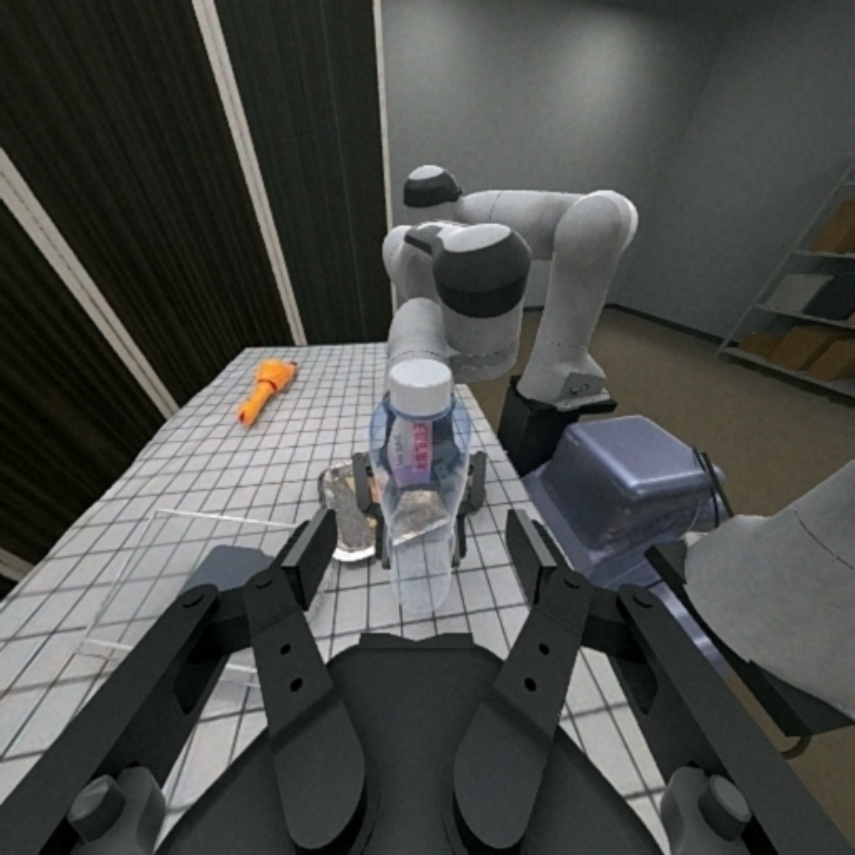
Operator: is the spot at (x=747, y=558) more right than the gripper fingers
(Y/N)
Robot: Y
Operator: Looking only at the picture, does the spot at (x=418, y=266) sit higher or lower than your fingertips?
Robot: The spot at (x=418, y=266) is higher in the picture.
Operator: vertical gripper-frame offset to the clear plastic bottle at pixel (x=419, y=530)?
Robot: You need 21 millimetres down.
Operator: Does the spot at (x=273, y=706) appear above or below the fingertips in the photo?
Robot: In the photo, the spot at (x=273, y=706) is below the fingertips.
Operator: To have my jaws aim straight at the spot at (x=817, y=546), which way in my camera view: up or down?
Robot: Down.
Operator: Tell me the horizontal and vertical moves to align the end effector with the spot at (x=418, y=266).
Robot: 11 millimetres left and 198 millimetres up in the gripper frame.
